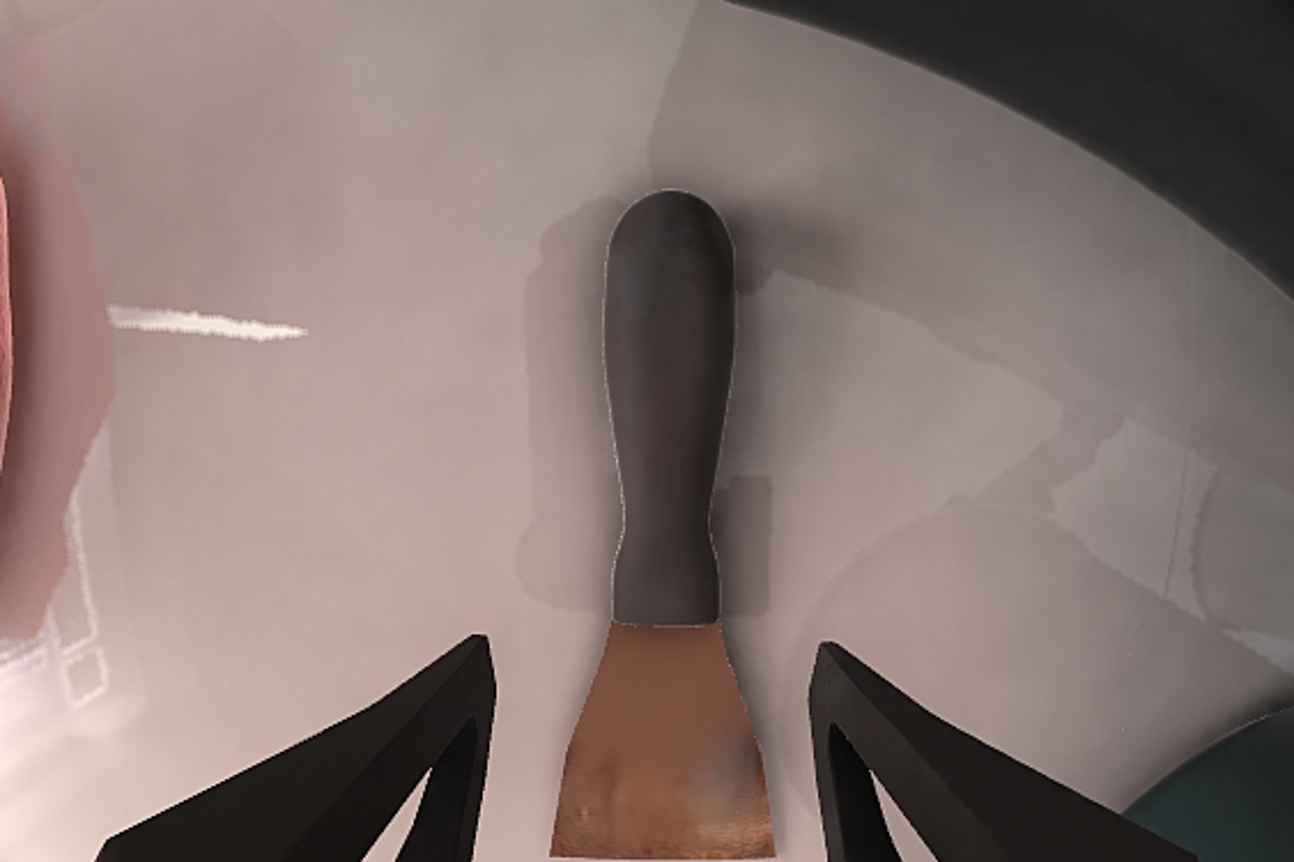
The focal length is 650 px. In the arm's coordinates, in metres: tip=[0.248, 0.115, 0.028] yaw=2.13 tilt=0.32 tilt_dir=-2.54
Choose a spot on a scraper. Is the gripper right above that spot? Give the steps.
Scraper: pixel (663, 332)
Spot straight below the gripper: (656, 585)
Error right in the picture ~ 0.000 m
Error up in the picture ~ 0.062 m
Picture right, in the arm's axes = (cos(yaw), sin(yaw)) = (cos(2.13), sin(2.13)) = (-0.531, 0.848)
Picture up, in the arm's axes = (-sin(yaw), cos(yaw)) = (-0.848, -0.531)
Move = error right * picture right + error up * picture up = 0.000 * (-0.531, 0.848) + 0.062 * (-0.848, -0.531) = (-0.053, -0.033) m
Goal = tip + move = (0.248, 0.115) + (-0.053, -0.033) = (0.195, 0.082) m
Distance to move = sqrt((-0.053)**2 + (-0.033)**2) = 0.062 m
Lined up (within 0.02 m)? 0.062 >= 0.02, so no
